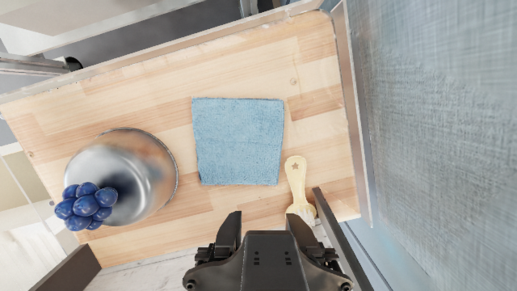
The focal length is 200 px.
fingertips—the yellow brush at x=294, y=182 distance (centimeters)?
9.3

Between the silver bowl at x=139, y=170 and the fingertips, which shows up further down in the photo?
the fingertips

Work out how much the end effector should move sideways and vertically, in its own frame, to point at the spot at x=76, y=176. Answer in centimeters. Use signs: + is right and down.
[-19.1, -3.4]

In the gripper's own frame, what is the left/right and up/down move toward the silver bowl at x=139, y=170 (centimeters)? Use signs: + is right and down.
[-12.8, -4.0]

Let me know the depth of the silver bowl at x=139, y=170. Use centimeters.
21.0

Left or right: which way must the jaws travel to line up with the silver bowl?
left

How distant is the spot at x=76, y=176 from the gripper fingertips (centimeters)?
19.6

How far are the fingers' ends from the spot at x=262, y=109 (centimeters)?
12.3

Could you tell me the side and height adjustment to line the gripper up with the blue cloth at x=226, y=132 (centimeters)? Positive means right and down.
[-4.2, -7.3]

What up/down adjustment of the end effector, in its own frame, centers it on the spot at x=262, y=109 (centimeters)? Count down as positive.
-10.0

